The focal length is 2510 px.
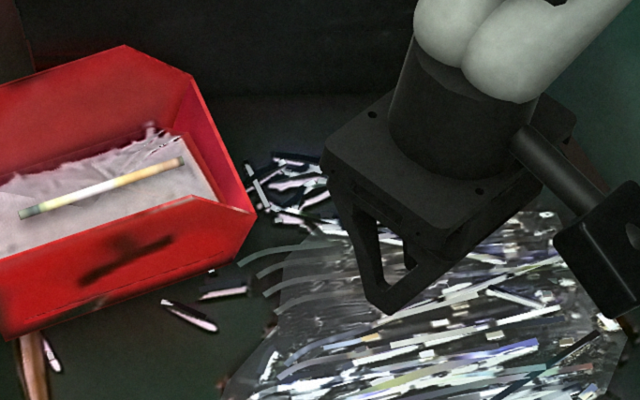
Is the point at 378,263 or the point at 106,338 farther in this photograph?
the point at 106,338

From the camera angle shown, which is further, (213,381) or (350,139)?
(213,381)

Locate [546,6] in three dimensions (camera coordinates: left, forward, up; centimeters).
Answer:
(-8.9, 98.2, 7.6)

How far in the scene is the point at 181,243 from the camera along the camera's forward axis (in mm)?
1192

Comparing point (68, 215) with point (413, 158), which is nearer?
point (413, 158)

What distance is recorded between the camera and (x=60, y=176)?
49.04 inches

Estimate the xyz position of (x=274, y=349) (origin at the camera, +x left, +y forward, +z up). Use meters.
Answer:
(0.022, 1.191, -0.071)

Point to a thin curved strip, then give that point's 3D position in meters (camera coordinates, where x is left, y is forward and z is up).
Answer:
(291, 360), at (0.013, 1.187, -0.076)

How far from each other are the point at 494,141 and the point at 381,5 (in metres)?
0.230

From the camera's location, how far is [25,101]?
1.221 m

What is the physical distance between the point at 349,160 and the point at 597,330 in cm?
21.8

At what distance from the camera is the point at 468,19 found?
99.3cm

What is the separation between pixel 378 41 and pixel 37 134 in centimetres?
17.5

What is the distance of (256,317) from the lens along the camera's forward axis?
3.955 feet

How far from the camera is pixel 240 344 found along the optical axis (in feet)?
3.927

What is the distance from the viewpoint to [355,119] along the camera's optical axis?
1039mm

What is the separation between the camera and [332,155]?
102.3 cm

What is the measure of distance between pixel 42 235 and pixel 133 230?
6.7 cm

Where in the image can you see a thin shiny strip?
(322, 380)
